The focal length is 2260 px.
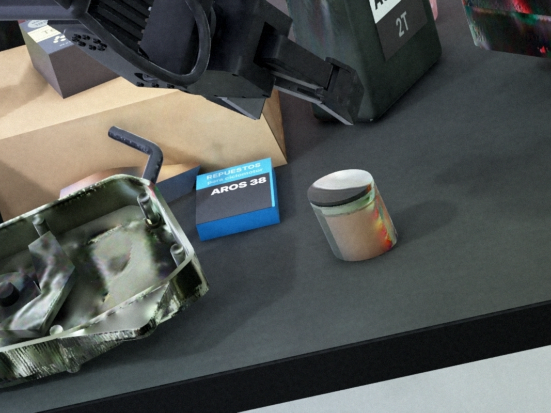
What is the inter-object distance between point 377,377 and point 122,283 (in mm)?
198

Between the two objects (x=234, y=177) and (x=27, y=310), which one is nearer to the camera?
(x=27, y=310)

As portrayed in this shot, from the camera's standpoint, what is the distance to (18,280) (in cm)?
158.1

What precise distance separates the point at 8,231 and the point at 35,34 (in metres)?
0.274

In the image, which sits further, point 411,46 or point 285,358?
point 411,46

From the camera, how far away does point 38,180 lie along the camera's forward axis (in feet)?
5.827

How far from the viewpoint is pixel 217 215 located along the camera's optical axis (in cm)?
169.8

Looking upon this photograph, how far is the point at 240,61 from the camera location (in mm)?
1443

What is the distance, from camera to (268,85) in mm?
1463

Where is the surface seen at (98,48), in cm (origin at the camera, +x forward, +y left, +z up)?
(139.3, 10.9, 9.7)

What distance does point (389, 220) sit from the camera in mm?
1608

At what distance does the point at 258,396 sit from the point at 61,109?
0.363 metres

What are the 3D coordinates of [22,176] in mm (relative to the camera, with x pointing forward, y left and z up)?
(1774, 198, 24)

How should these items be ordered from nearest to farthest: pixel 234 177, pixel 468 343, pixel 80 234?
pixel 468 343 → pixel 80 234 → pixel 234 177

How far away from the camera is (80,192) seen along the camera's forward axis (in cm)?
160.1

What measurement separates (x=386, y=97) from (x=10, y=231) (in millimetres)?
358

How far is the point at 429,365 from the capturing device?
150.8cm
